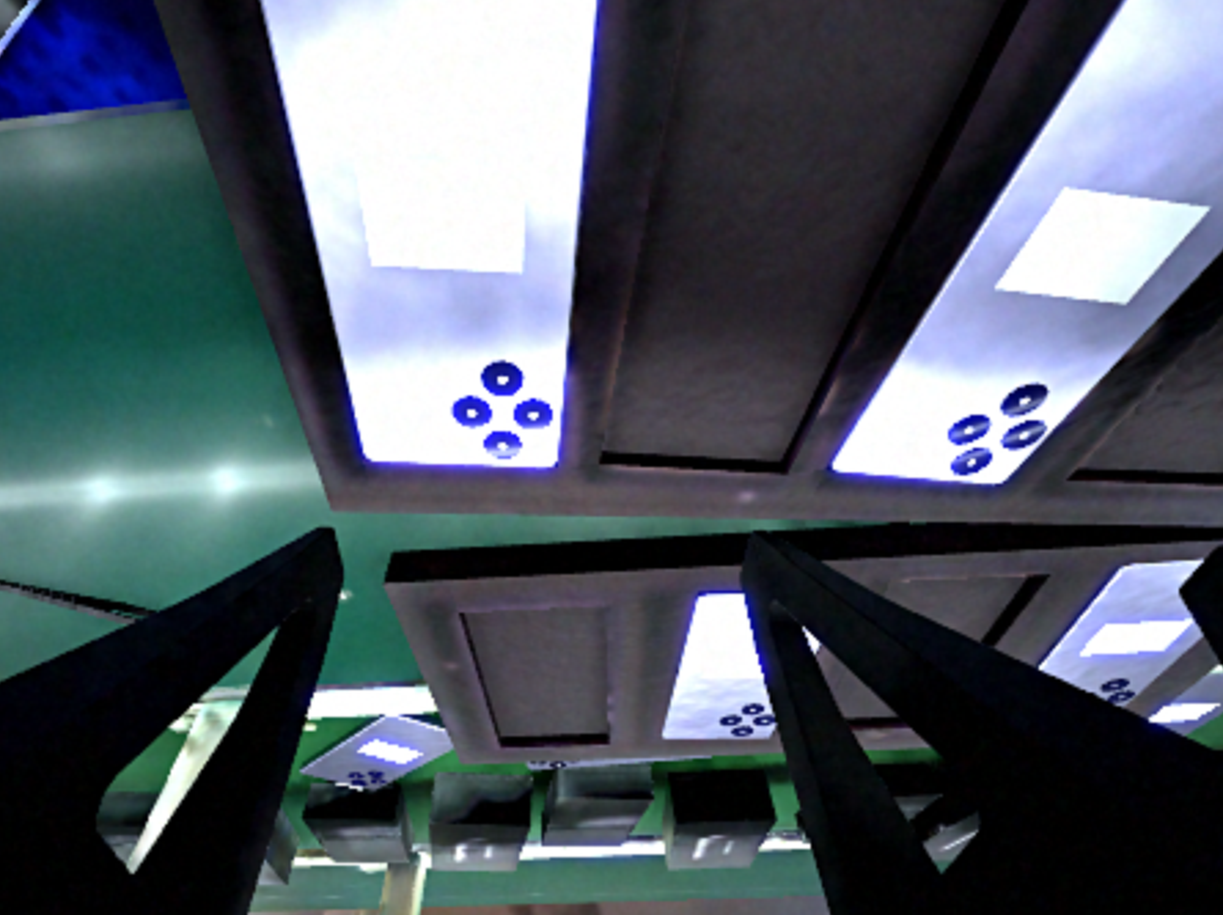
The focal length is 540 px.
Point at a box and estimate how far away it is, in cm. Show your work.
Position in the image: (614, 811)
Endpoints: (544, 805), (648, 805)
Size in pixels = 648 - 544 = 104 px
Physical size ≈ 9.6 cm
Distance from the camera = focal length · physical size / size in pixels = 540 · 9.6 / 104 = 49.8 cm
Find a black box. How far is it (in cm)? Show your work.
Position in the image: (729, 828)
Endpoints: (662, 818), (777, 818)
Size in pixels = 777 - 662 = 115 px
Physical size ≈ 11.0 cm
Distance from the camera = focal length · physical size / size in pixels = 540 · 11.0 / 115 = 51.7 cm
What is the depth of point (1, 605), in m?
0.312
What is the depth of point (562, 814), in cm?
49.9
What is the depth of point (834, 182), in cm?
15.3
